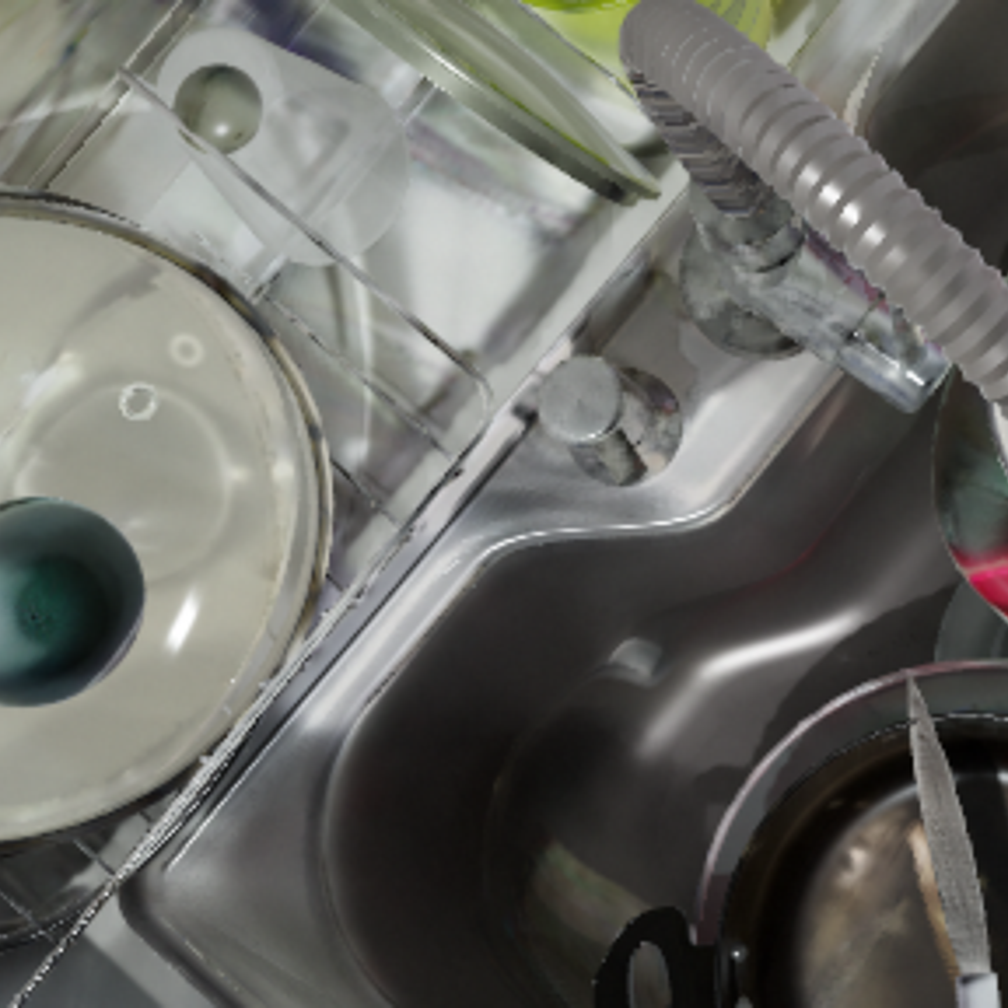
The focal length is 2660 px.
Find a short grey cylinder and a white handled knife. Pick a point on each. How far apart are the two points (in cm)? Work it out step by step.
Short grey cylinder: pixel (600, 425), depth ≈ 75.4 cm
White handled knife: pixel (957, 880), depth ≈ 86.6 cm
Difference in the image plane ≈ 18.0 cm
Depth difference = 86.6 − 75.4 = 11.2 cm
Total distance = √(difference in the image plane² + depth difference²) = √(18.0² + 11.2²) = 21.2 cm
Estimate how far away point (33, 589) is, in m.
0.713
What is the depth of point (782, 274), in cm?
71.5
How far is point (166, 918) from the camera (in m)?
0.819
